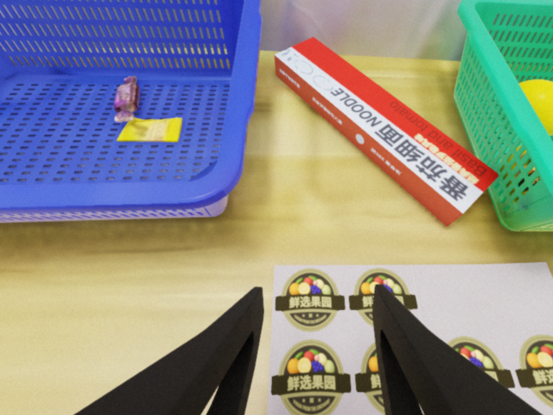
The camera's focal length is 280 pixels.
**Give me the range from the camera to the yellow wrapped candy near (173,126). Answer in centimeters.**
About 30.5 cm.

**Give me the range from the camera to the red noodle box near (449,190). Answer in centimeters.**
About 25.9 cm.

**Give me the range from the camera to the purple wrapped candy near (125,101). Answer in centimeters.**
About 30.6 cm.

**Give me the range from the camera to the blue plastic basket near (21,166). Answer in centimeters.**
About 27.8 cm.

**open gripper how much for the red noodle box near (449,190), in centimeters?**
About 7.1 cm.

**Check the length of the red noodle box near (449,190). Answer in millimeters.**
About 273 mm.

